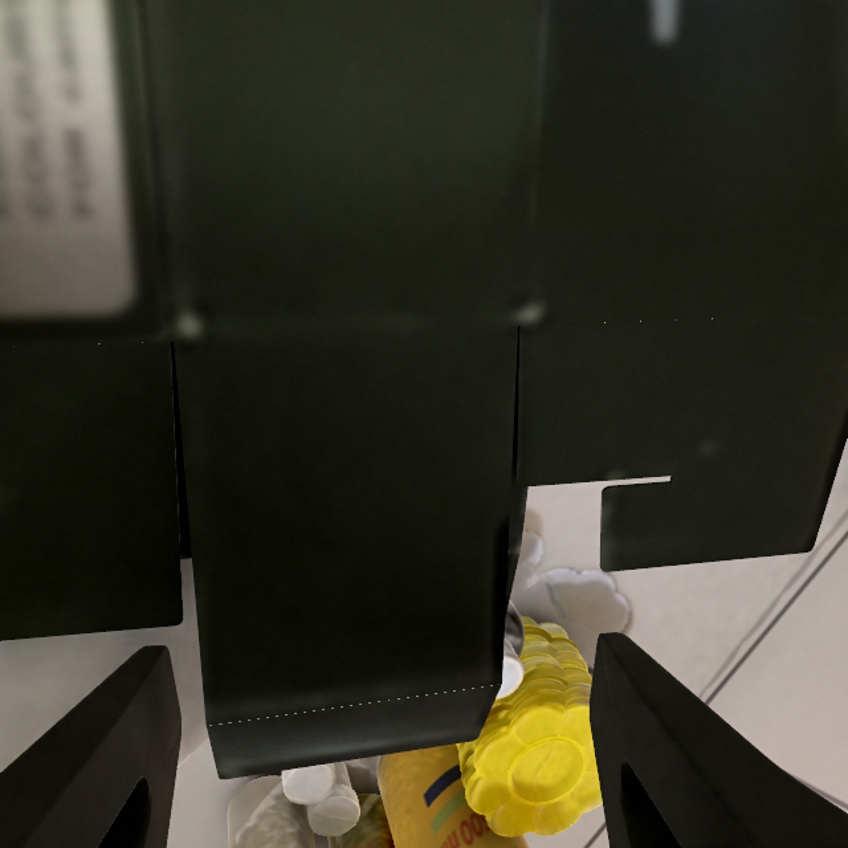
Input: Right or left: which way to slide the gripper toward the small whitish container located at x=321, y=816?
Output: The lateral correction needed for the small whitish container located at x=321, y=816 is to the left.
Input: Right or left: which way to slide the gripper toward point x=822, y=52?
Output: The lateral correction needed for point x=822, y=52 is to the right.
Input: Right or left: which way to slide the gripper toward point x=264, y=839?
Output: The lateral correction needed for point x=264, y=839 is to the left.
Input: Right or left: which way to slide the gripper toward point x=94, y=676?
Output: The lateral correction needed for point x=94, y=676 is to the left.
Input: What forward advance puts the fingertips level with the small whitish container located at x=321, y=816? (in centimeters)
Output: Along the tool axis, the small whitish container located at x=321, y=816 sits beyond the tool tip by 24.5 cm.
